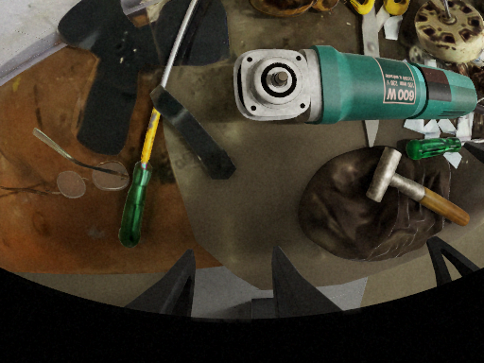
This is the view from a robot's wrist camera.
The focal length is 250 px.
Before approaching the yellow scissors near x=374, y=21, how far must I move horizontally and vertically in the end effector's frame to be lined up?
Move 6.7 in right and 6.1 in up.
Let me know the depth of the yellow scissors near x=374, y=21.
It's roughly 9.2 in from the lens.
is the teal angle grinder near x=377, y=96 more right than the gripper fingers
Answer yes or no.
yes
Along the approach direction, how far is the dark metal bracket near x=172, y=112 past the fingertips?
Estimated 6.2 in.
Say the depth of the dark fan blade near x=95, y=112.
Somewhere near 10.3 in.
